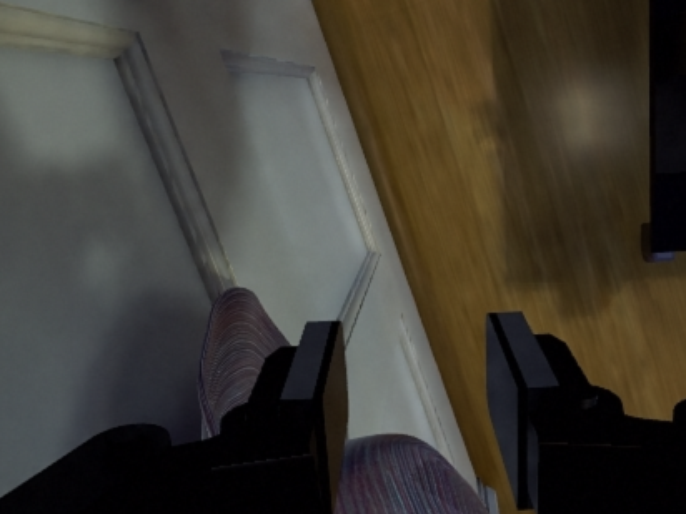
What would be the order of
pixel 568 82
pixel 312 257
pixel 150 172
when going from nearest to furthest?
pixel 150 172
pixel 312 257
pixel 568 82

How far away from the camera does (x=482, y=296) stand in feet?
4.692

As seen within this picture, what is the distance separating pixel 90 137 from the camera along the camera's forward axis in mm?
417

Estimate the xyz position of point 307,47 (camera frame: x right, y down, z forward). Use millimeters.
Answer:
(-48, -290, 1133)

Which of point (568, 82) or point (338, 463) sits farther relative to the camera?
point (568, 82)

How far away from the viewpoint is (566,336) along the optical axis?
1426 mm

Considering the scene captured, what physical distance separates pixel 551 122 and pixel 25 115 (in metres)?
1.123

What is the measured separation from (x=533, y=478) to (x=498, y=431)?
27mm

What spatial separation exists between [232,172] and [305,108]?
502 mm

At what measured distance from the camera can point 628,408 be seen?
143.9 cm

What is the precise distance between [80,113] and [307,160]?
1.819 feet

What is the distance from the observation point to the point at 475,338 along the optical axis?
1447mm

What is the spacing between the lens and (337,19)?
1.366 m

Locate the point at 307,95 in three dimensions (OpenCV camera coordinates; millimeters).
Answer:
(-47, -219, 1109)

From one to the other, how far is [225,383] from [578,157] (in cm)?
110.0

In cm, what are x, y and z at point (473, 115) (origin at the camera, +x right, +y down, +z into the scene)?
(22.4, -24.2, 137.0)

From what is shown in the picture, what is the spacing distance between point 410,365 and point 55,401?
93.5cm

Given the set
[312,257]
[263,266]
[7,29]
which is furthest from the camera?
[312,257]

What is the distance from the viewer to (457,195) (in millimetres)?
1400

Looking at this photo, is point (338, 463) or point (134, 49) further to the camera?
point (134, 49)

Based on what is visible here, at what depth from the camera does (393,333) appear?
3.485 feet

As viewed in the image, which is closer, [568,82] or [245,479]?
[245,479]

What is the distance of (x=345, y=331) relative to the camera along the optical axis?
0.794 meters
